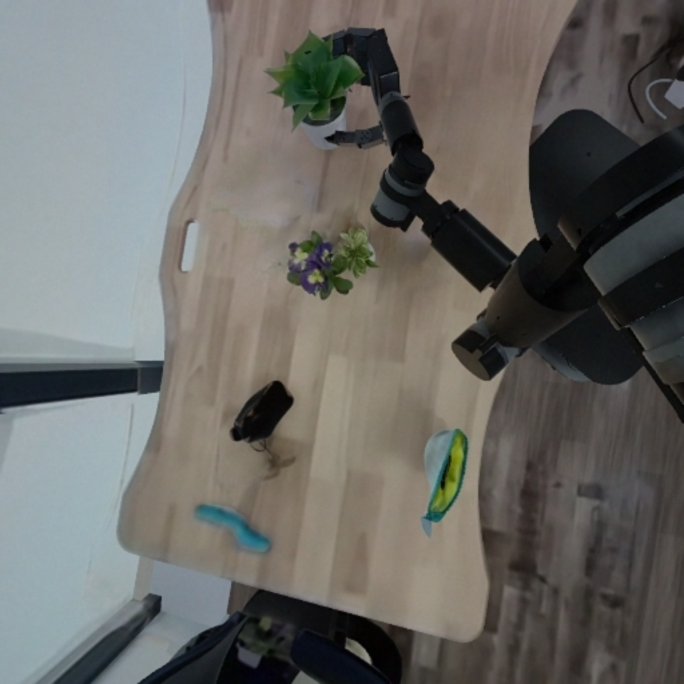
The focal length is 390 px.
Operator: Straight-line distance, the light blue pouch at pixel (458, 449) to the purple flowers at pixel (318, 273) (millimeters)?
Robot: About 382 mm, straight-line.
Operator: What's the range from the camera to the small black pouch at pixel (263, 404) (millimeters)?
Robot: Approximately 763 mm.
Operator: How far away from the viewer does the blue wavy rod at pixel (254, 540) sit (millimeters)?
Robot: It's about 834 mm away.
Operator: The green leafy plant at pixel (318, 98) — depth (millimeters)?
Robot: I'd estimate 730 mm.
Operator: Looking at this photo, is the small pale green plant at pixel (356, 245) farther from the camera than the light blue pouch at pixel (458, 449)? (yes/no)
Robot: Yes
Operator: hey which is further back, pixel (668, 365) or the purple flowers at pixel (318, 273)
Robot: The purple flowers at pixel (318, 273) is further away.
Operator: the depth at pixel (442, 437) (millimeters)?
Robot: 682 mm.
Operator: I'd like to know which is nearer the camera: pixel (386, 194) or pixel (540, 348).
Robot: Pixel (386, 194), I think.
